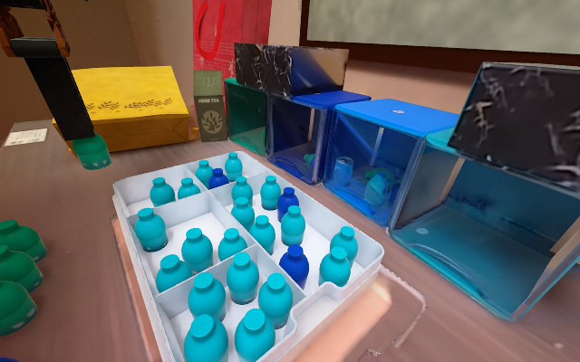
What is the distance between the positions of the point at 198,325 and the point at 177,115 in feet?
1.232

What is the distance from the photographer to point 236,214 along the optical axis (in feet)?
0.771

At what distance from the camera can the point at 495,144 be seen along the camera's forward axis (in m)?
0.163

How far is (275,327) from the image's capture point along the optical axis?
6.64 inches

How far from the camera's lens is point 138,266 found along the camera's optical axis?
19.1cm

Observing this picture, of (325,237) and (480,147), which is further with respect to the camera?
(325,237)

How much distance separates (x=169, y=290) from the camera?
16.1cm

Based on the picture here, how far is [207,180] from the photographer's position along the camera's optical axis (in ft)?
1.004

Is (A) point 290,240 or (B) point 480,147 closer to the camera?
(B) point 480,147

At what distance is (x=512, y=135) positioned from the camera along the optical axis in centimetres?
15.4

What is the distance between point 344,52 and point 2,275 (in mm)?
442

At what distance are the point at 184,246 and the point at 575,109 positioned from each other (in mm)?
271

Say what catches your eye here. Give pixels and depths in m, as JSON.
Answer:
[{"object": "small green cylinder", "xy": [96, 157], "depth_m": 0.227}, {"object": "black marble box", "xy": [292, 65], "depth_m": 0.302}, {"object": "small teal cylinder", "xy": [209, 335], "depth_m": 0.132}]

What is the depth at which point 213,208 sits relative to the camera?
27.0cm

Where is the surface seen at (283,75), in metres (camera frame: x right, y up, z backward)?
(-0.009, 0.143, -0.316)

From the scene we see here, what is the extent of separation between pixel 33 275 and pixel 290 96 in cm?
31.1

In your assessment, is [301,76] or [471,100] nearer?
[471,100]

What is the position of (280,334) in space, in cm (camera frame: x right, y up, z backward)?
(-0.7, -11.1, -16.9)
